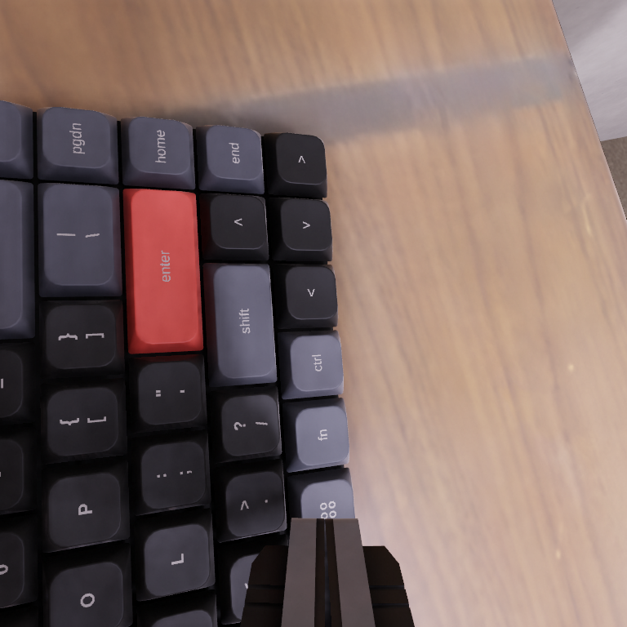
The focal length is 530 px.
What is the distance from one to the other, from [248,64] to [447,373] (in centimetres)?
11.9

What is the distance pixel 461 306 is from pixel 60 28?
14.9cm

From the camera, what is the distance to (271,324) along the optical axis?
138 millimetres

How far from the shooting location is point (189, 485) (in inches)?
4.91

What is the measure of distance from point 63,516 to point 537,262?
0.566 ft

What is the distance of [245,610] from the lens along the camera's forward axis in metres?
0.088

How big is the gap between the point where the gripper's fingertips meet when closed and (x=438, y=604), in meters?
0.080

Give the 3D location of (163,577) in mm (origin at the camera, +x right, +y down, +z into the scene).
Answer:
(-34, 60, 120)

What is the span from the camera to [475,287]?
7.30 inches

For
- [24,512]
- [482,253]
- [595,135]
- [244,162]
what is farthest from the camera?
[595,135]

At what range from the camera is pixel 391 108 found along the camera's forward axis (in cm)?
18.4

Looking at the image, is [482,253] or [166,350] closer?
[166,350]

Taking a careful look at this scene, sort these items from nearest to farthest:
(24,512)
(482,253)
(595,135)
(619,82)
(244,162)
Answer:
(24,512)
(244,162)
(482,253)
(595,135)
(619,82)

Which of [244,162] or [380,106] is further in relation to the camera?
[380,106]

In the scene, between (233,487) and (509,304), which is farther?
(509,304)

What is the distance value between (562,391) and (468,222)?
0.231ft

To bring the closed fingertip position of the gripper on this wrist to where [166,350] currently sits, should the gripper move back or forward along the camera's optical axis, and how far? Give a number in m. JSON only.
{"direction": "forward", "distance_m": 0.027}

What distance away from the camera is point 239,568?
12.6 centimetres

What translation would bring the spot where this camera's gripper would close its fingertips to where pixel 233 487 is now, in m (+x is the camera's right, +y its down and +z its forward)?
(-0.022, -0.010, 0.025)

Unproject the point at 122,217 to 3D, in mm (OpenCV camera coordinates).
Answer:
(-49, -25, 136)

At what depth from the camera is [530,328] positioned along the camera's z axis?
0.627 feet

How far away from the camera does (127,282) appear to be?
129mm

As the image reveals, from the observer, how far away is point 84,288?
0.404ft

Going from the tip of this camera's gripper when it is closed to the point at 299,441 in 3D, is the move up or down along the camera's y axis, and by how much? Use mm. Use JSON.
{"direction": "up", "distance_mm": 20}

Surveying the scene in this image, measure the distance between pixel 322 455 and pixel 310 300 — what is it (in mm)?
41

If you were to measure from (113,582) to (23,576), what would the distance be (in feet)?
0.059

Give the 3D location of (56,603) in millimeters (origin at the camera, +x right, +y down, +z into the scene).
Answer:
(-54, 61, 111)
